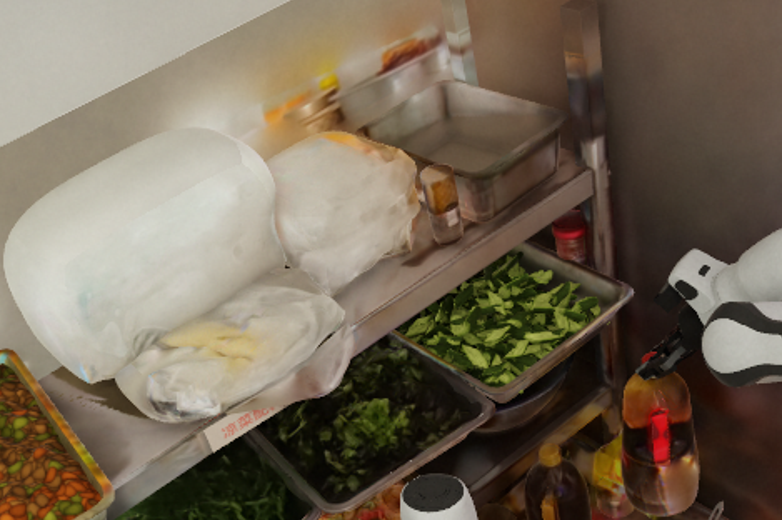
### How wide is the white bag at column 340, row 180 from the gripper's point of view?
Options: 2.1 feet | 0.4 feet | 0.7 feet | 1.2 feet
0.7 feet

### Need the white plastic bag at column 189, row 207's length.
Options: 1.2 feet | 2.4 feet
1.2 feet

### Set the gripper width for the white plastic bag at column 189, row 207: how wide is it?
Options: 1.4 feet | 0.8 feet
0.8 feet

